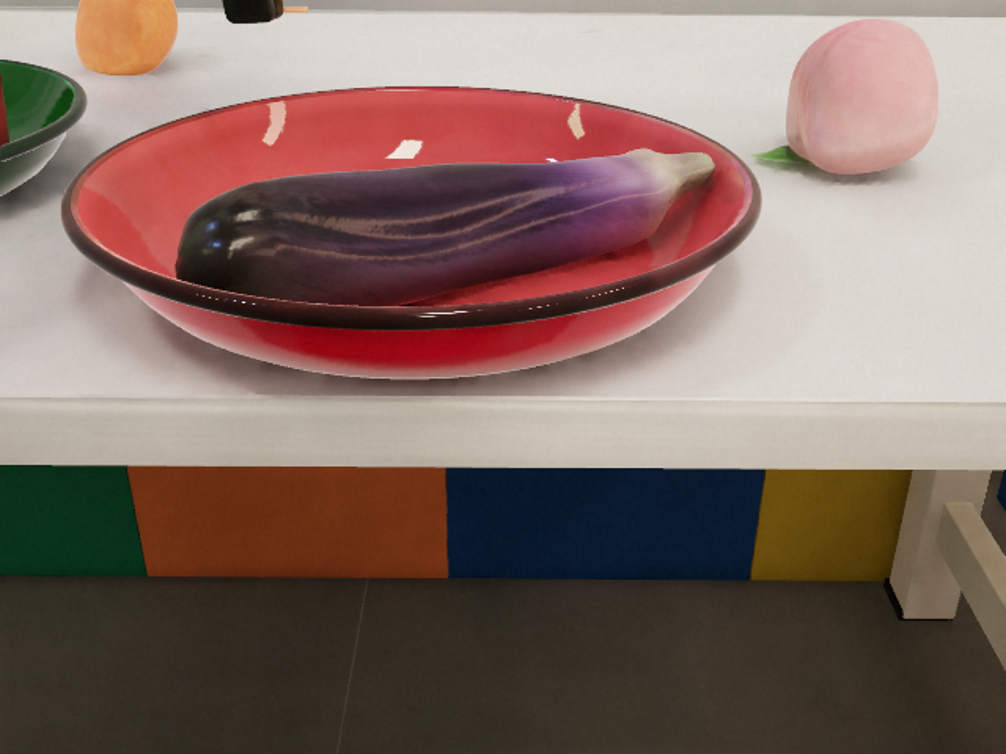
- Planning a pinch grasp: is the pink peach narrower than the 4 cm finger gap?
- no
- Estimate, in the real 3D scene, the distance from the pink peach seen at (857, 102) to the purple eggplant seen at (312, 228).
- ~26.4 cm
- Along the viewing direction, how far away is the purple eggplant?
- ~34.3 cm
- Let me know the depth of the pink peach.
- ~48.0 cm
